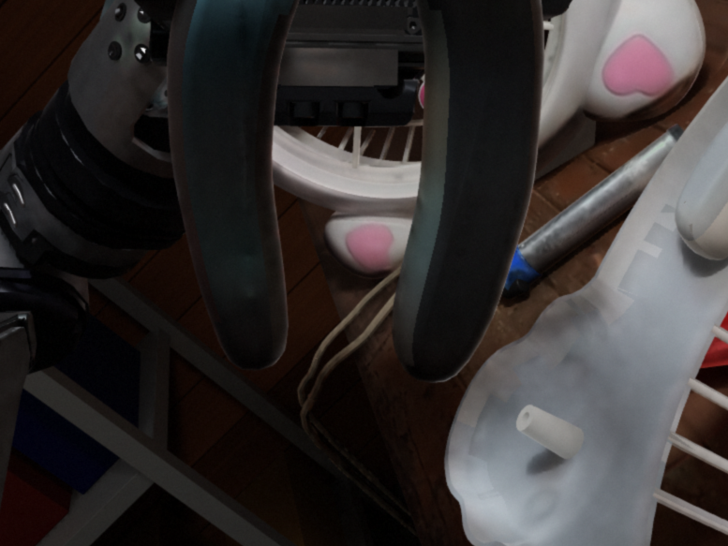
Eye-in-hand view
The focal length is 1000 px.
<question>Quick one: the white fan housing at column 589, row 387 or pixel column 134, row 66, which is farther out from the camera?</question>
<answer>Pixel column 134, row 66.</answer>
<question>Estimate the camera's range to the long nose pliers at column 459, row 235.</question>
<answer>15.2 cm.</answer>
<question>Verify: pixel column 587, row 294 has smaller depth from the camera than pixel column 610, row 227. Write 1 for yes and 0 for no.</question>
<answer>1</answer>
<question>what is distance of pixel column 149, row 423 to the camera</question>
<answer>127.3 cm.</answer>
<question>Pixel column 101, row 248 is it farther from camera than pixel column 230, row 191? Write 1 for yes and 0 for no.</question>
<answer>1</answer>
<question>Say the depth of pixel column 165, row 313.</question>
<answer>155.9 cm.</answer>
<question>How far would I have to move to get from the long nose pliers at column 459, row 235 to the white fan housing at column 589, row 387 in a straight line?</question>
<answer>12.6 cm.</answer>
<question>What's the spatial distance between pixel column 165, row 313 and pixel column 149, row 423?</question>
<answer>31.7 cm.</answer>
